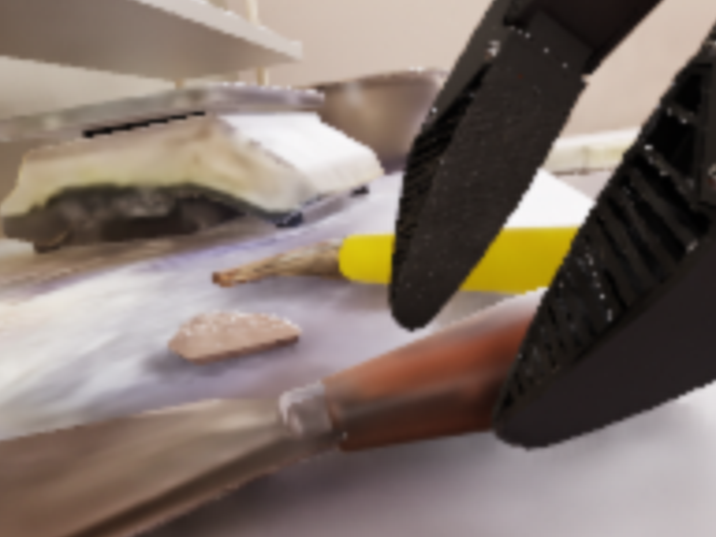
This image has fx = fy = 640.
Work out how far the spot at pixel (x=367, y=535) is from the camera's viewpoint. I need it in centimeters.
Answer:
11 centimetres or so.
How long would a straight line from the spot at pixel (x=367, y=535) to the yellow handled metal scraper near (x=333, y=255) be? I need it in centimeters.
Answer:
Approximately 23 centimetres.
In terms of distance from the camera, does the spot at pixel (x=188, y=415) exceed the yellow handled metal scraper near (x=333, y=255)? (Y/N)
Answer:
N
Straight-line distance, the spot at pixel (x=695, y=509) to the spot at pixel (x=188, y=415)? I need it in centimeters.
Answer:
approx 11 centimetres
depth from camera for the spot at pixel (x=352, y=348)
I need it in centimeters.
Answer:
About 23 centimetres.
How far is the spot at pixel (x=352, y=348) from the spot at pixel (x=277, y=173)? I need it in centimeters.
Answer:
About 38 centimetres, straight-line.
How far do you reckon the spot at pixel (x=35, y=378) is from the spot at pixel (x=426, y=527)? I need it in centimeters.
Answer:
About 19 centimetres.
